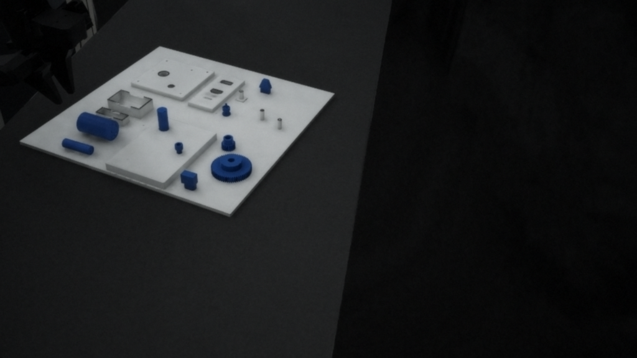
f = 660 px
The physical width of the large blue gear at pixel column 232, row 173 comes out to 6.2 centimetres.
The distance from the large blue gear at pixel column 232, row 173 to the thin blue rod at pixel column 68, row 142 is 26.8 centimetres.
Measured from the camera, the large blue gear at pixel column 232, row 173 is 99.3 centimetres away.
